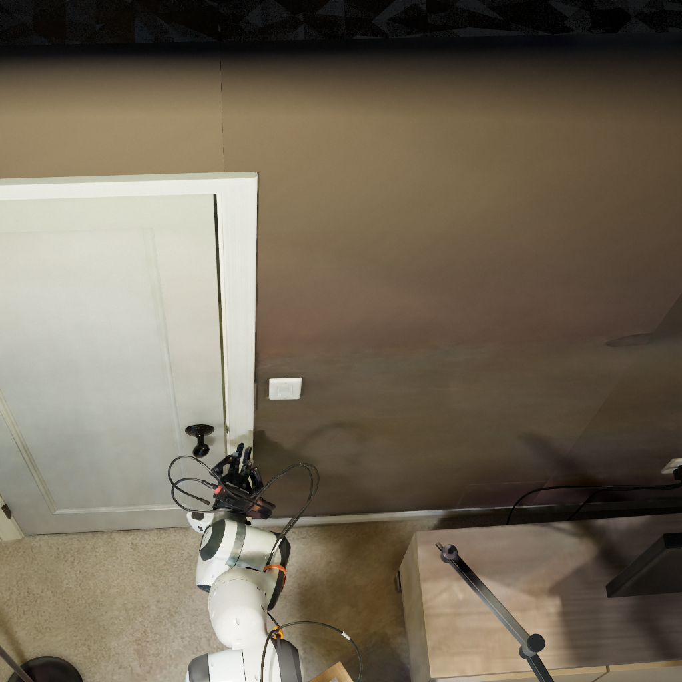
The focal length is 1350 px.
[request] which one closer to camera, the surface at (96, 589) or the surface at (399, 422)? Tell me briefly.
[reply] The surface at (399, 422) is closest.
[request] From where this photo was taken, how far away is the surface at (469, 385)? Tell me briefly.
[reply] 3.02m, roughly.
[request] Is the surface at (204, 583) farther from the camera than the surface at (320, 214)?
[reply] Yep.
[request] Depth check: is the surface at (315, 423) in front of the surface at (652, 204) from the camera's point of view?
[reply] Nope.
